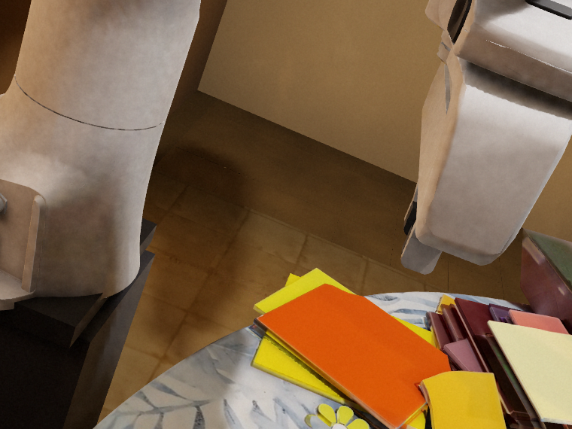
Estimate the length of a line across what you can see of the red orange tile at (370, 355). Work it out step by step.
Physical span ≈ 14.2 cm
Edge pixels: (296, 298), (425, 397)
Span in pixels = √((425 − 296)² + (397 − 298)²) = 163 px
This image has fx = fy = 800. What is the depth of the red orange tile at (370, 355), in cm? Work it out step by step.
Depth = focal length × physical span ÷ span in pixels = 800 × 14.2 ÷ 163 = 69.7 cm
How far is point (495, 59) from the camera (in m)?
0.311
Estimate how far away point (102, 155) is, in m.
0.555
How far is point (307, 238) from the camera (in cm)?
230.0
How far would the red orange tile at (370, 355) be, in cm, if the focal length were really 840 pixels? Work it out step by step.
Depth = focal length × physical span ÷ span in pixels = 840 × 14.2 ÷ 163 = 73.2 cm
